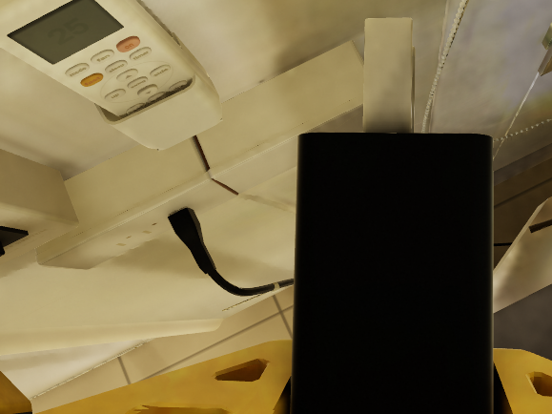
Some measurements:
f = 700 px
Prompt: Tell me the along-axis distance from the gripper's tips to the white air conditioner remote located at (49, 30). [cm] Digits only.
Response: 17.2

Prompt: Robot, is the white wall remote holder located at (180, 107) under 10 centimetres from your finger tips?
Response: No

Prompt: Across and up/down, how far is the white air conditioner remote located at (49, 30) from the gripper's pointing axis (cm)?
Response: left: 13.3, down: 1.3

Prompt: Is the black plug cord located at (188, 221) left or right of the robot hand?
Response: left

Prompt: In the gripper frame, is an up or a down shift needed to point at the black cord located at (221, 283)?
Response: down

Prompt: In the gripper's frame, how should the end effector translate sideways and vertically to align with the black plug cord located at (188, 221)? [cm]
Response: left: 14.6, down: 19.5

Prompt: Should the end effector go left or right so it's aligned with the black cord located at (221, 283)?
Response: left

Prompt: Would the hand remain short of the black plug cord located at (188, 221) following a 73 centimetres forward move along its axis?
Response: No

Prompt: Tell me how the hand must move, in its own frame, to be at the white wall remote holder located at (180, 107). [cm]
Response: left: 11.8, down: 8.2, forward: 25.5

